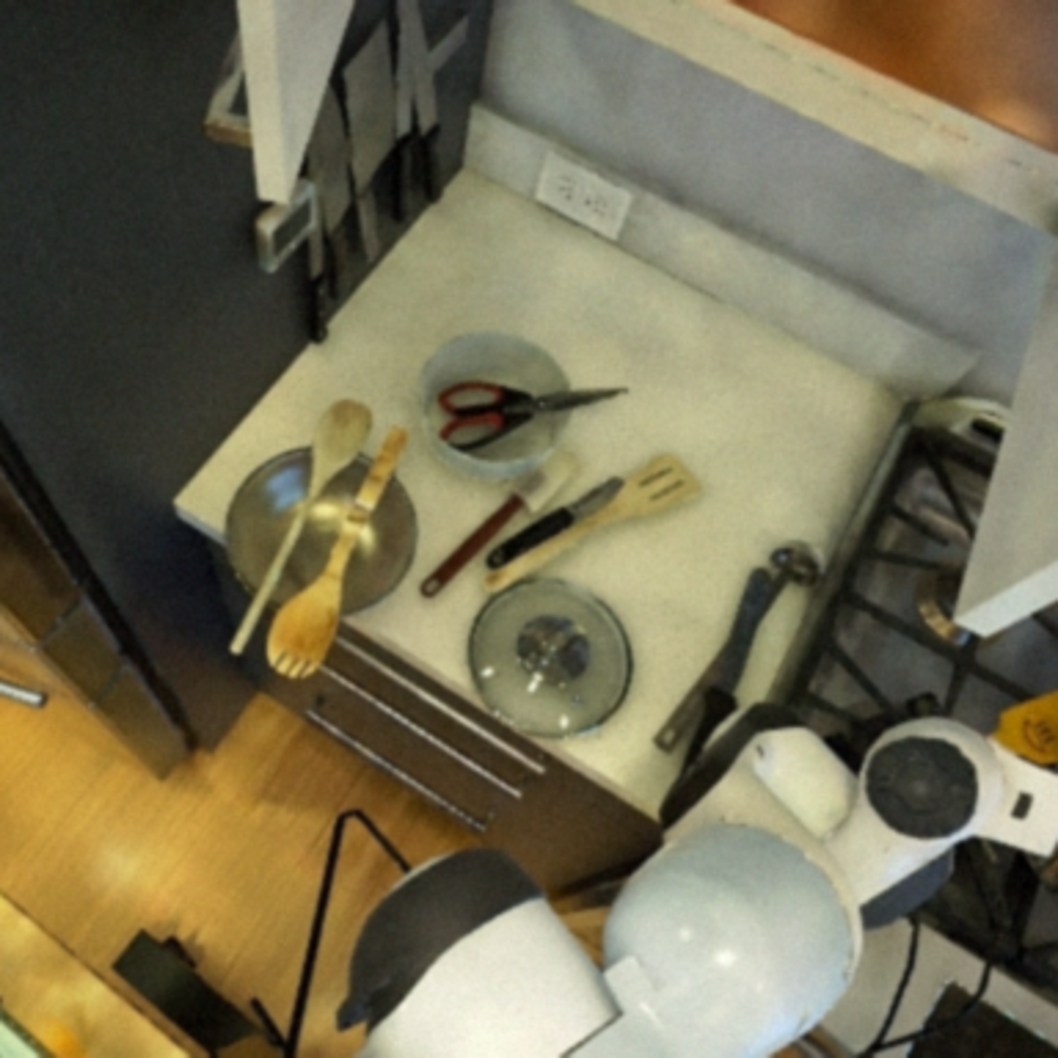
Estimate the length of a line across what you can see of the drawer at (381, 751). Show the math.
True size ≈ 66.6 cm
Endpoints: (245, 661), (575, 881)
Size in pixels = √((575 − 245)² + (881 − 661)²) = 397 px
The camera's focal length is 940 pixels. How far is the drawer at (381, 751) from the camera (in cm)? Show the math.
Depth = focal length × true size / size in pixels = 940 × 66.6 / 397 = 157.7 cm
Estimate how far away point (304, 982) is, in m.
0.464
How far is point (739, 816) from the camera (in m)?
0.550
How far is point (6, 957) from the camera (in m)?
0.864
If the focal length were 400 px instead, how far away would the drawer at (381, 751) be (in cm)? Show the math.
Depth = focal length × true size / size in pixels = 400 × 66.6 / 397 = 67.1 cm
